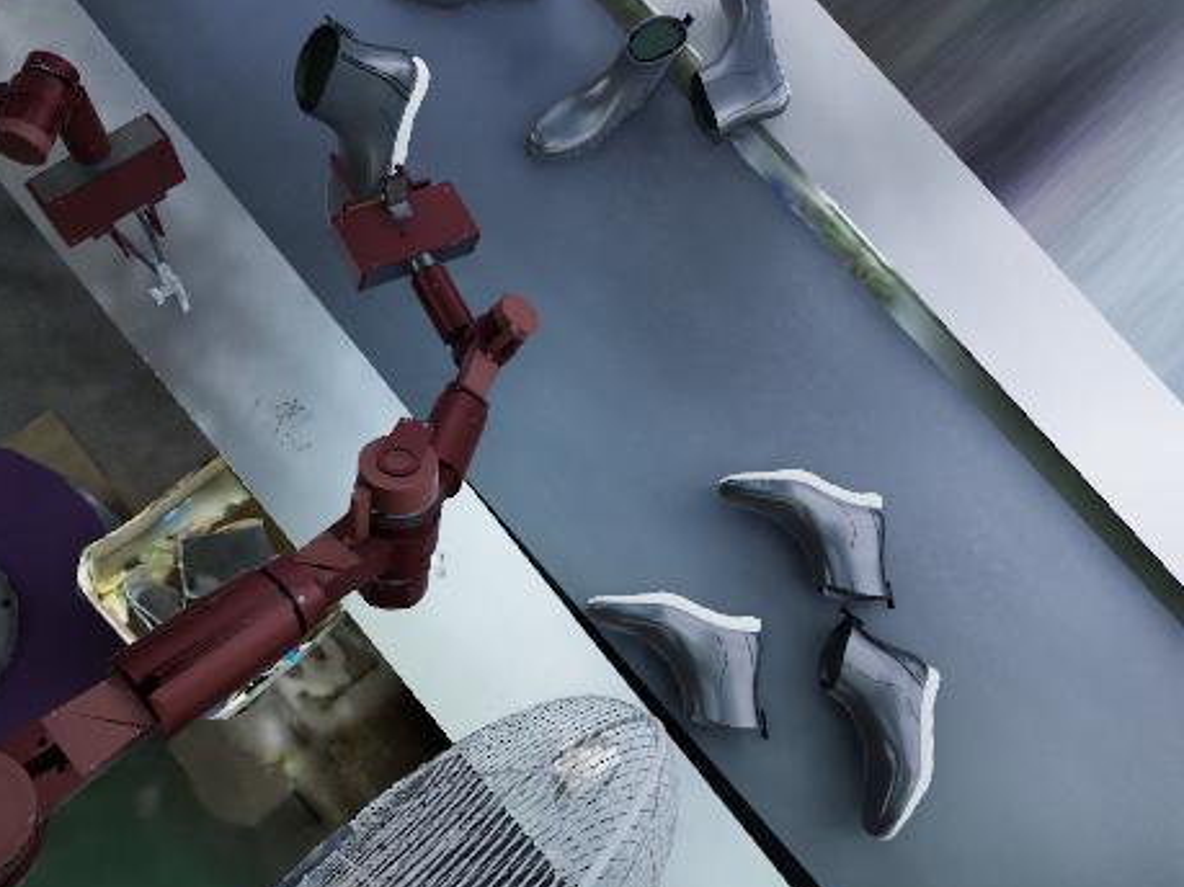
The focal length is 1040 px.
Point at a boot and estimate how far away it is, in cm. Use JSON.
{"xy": [728, 700], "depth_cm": 132.5}
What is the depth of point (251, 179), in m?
1.48
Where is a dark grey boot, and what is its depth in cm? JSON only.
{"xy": [375, 117], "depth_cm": 122.2}
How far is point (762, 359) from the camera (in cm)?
151.9
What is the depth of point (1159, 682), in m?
1.48
